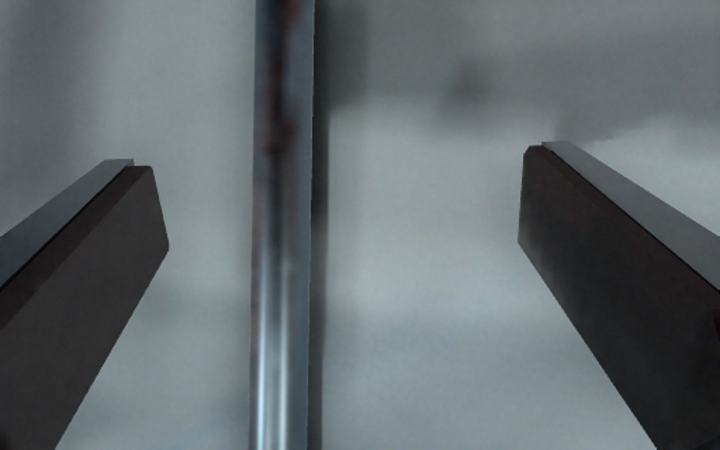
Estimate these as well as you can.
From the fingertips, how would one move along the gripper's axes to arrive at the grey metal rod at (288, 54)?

1.0 cm to the left / 1.6 cm up / 3.6 cm forward

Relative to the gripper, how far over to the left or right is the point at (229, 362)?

2.6 cm to the left

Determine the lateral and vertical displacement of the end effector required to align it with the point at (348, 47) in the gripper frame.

0.2 cm to the right / 1.6 cm up

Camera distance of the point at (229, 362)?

11.8 cm

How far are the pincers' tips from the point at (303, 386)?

4.8 cm

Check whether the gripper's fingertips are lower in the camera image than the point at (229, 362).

no

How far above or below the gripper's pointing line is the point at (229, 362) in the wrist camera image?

4.9 cm down

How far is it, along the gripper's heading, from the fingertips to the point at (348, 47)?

4.6 cm

